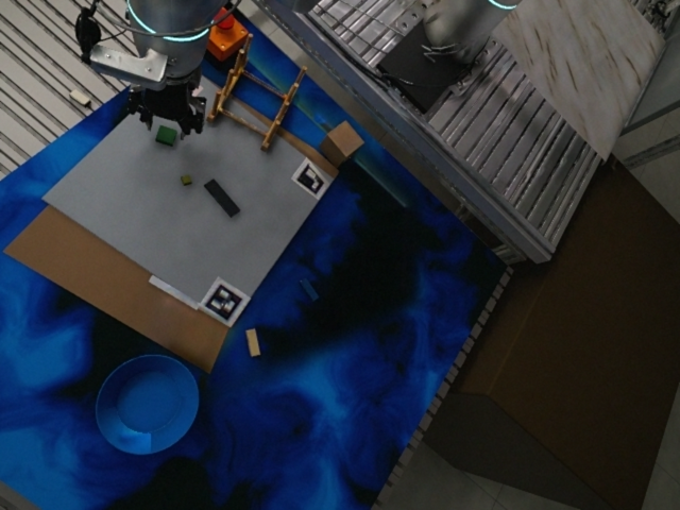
Is the gap between the camera and the spot at pixel <16, 159> smaller than 50 inches?
Answer: yes
Please identify which of the wooden rack at pixel <234, 78> and the blue bowl at pixel <141, 417> is nearest the camera.
Answer: The blue bowl is nearer the lens.
What's the range from the camera to the brown sheet at pixel <164, 316>?
Answer: 31.0 inches from the camera.
Of the spot at pixel <15, 417> and the black block at pixel <215, 186>, is the latter farther from the camera?
Answer: yes
Let me know whether the grey base plate at pixel <201, 260> is farther from the camera than 60 inches.
Answer: no
Is the spot at pixel <215, 151> further back in the scene than the spot at pixel <18, 227>?
Answer: yes
